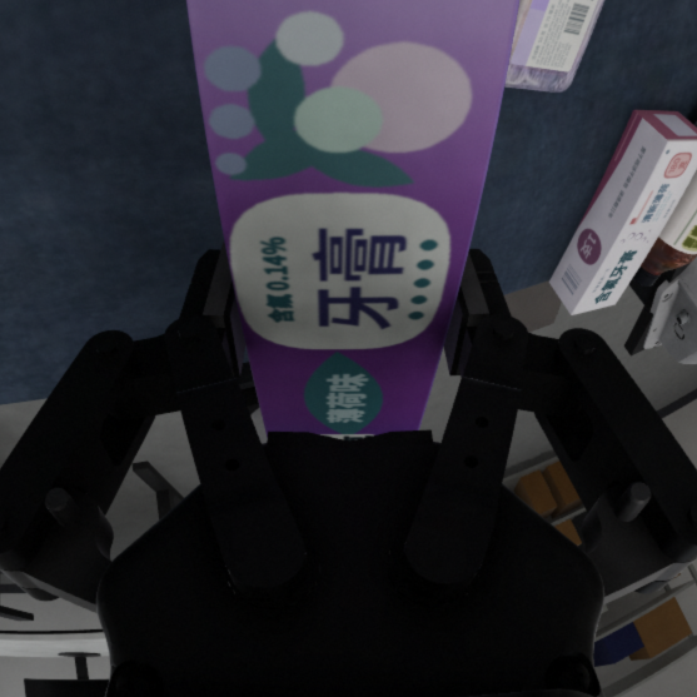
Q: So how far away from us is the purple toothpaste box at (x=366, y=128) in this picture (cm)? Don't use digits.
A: nine centimetres
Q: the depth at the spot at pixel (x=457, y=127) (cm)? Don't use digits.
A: nine centimetres
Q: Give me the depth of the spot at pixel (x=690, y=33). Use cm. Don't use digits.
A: thirty-one centimetres
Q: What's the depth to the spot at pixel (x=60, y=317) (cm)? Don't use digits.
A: thirty-seven centimetres
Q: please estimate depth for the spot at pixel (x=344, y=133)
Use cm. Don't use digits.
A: nine centimetres
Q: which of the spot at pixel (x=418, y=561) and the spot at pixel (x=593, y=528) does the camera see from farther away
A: the spot at pixel (x=593, y=528)
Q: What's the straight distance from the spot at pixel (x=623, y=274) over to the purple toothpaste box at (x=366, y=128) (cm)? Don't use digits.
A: forty-four centimetres
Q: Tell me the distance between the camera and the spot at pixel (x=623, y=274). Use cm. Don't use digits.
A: forty-five centimetres
